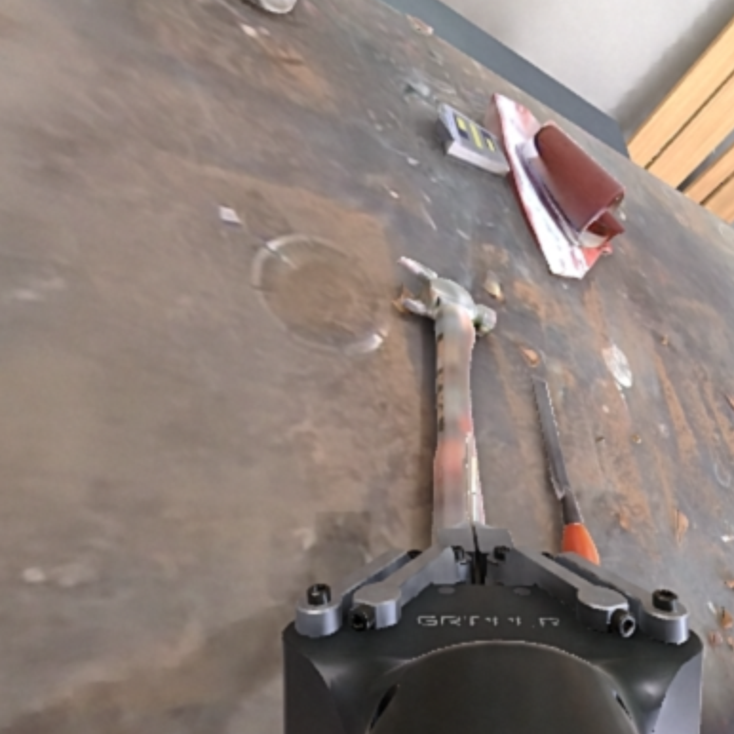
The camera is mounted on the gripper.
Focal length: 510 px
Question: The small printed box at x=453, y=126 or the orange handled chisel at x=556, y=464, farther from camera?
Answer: The small printed box

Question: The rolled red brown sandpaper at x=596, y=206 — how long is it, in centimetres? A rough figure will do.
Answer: 14 cm

